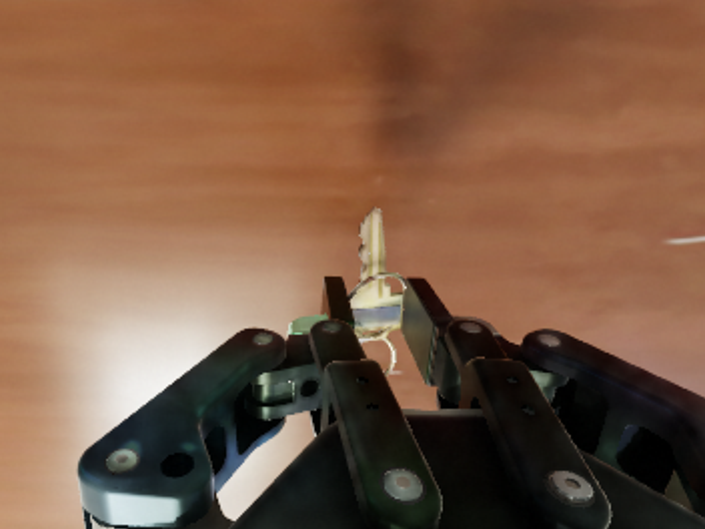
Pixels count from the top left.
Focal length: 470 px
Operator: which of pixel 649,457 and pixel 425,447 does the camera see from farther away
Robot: pixel 649,457
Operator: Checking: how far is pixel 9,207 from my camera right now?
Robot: 0.202 m
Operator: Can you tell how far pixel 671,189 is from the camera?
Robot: 0.237 m
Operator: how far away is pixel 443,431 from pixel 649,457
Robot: 0.058 m
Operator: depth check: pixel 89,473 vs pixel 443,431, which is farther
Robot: pixel 443,431
